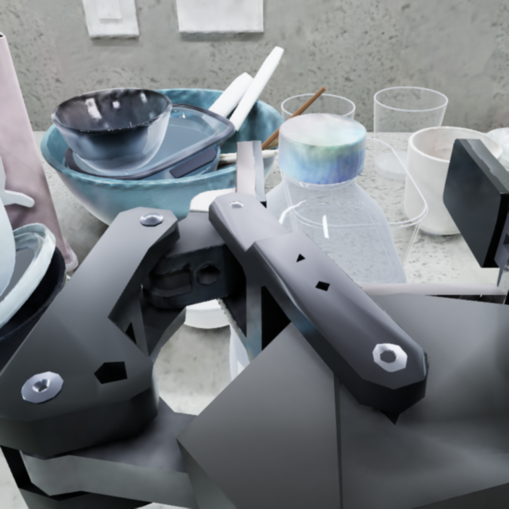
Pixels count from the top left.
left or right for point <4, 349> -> Left.
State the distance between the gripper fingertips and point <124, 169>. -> Point <124, 169> is 40.8 centimetres away.
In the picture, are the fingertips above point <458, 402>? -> Yes.
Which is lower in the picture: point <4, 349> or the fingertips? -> In the picture, point <4, 349> appears lower than the fingertips.
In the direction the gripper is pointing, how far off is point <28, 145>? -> 30.9 centimetres from the fingertips.
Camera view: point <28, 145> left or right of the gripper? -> I'm going with left.
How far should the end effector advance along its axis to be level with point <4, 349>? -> Point <4, 349> is 11.9 centimetres ahead.
